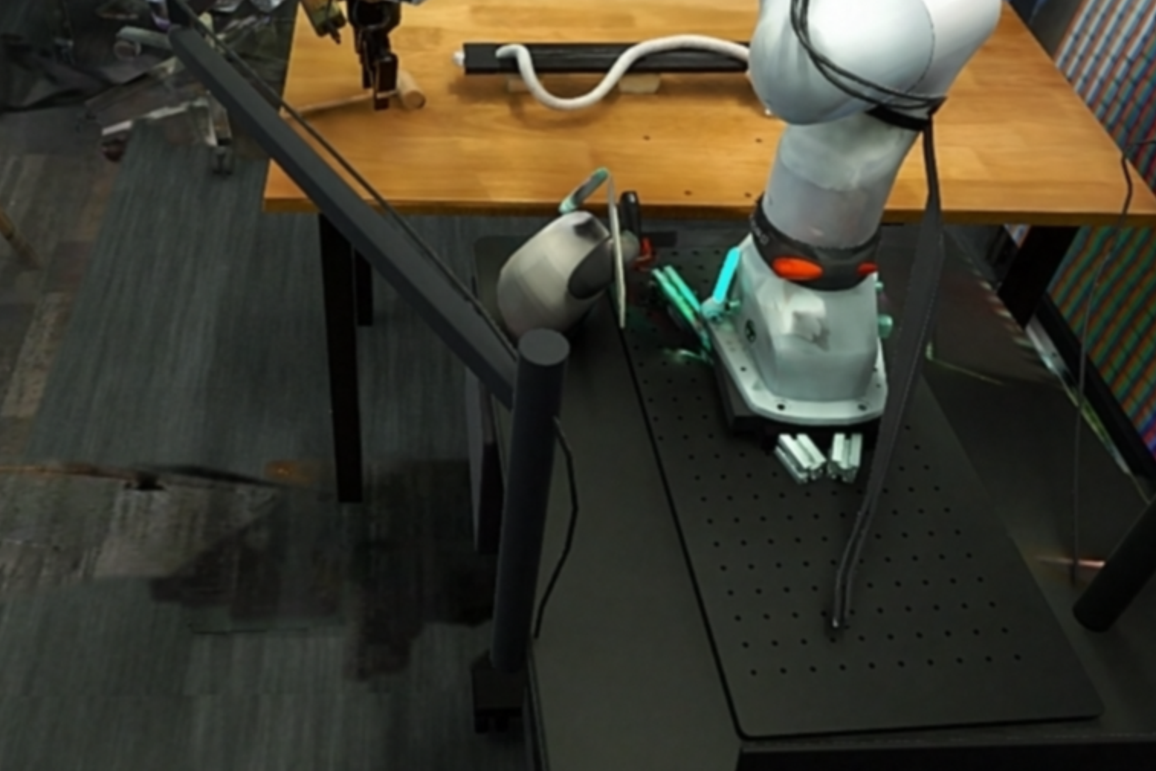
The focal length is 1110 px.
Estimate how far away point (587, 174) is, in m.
1.507
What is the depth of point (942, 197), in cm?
149.3
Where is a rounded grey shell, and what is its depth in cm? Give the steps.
Position in the image: (561, 303)
Endpoints: (497, 294), (634, 238)
Apparent size = √((634 − 497)² + (294 − 238)²) = 148 px
Real size ≈ 15.1 cm
Distance from the camera = focal length × real size ÷ apparent size = 1110 × 15.1 ÷ 148 = 113.2 cm
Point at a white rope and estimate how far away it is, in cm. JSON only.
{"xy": [631, 54], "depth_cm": 159.2}
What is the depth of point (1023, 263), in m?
1.630
